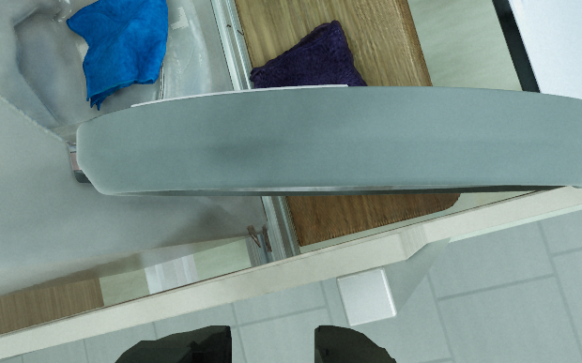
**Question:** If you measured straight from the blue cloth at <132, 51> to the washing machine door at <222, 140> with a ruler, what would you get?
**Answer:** Around 12.2 in

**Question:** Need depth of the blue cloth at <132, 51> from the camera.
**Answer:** Around 15.8 in

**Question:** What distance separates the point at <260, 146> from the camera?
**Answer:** Around 5.0 in

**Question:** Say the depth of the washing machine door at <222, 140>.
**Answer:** Around 5.1 in

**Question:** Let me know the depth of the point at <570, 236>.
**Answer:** Around 44.7 in

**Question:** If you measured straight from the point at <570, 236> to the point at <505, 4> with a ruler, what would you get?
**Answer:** Around 39.6 in

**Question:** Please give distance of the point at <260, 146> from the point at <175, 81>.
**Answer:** Around 12.9 in

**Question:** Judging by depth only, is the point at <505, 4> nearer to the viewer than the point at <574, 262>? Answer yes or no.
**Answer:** Yes

